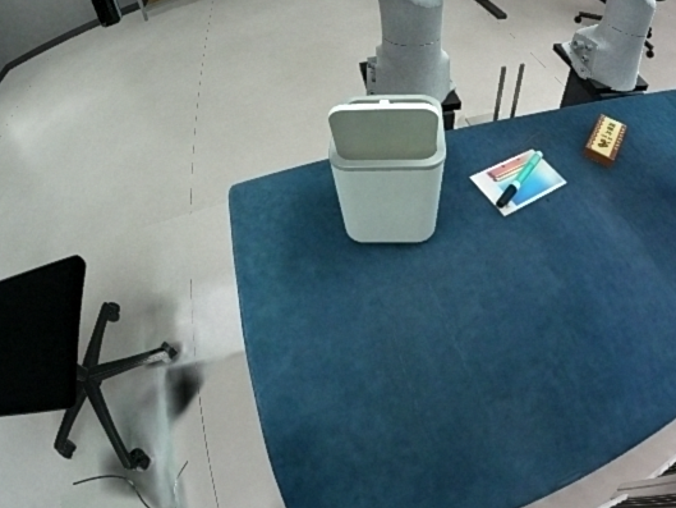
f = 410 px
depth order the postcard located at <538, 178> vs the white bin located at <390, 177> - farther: the postcard
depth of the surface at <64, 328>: 89.1 centimetres
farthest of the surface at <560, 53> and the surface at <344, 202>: the surface at <560, 53>
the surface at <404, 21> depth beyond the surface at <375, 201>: 7.9 centimetres
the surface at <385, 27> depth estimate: 62.6 centimetres
